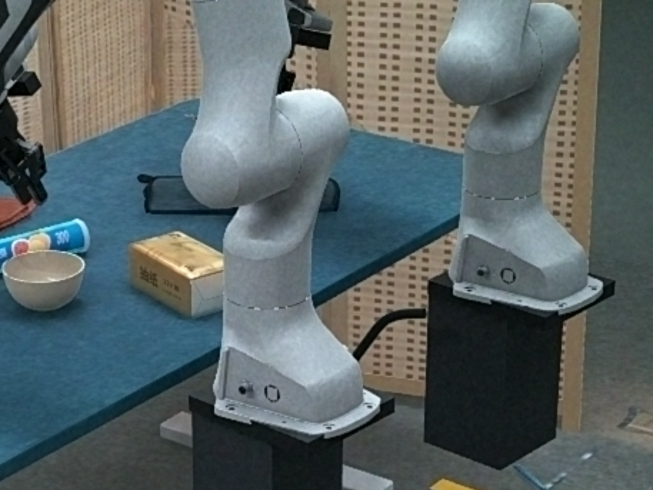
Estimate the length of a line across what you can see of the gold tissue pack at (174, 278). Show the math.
Real size ≈ 10.7 cm
Edge pixels: (162, 302), (194, 240)
Apparent size = √((194 − 162)² + (302 − 240)²) = 70 px
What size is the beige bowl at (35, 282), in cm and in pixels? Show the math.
Real size ≈ 10.9 cm
Edge pixels: (4, 280), (81, 280)
Apparent size = 81 − 4 = 77 px
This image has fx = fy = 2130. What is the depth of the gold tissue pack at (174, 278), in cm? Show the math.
Depth = focal length × real size ÷ apparent size = 2130 × 10.7 ÷ 70 = 325.6 cm
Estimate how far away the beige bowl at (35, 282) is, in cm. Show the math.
Depth = focal length × real size ÷ apparent size = 2130 × 10.9 ÷ 77 = 301.5 cm
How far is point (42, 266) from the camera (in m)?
3.11
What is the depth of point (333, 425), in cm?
265.5
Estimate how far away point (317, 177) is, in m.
2.63
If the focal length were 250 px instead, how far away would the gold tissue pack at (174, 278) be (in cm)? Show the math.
Depth = focal length × real size ÷ apparent size = 250 × 10.7 ÷ 70 = 38.2 cm
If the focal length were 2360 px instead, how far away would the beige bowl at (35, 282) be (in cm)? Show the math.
Depth = focal length × real size ÷ apparent size = 2360 × 10.9 ÷ 77 = 334.1 cm
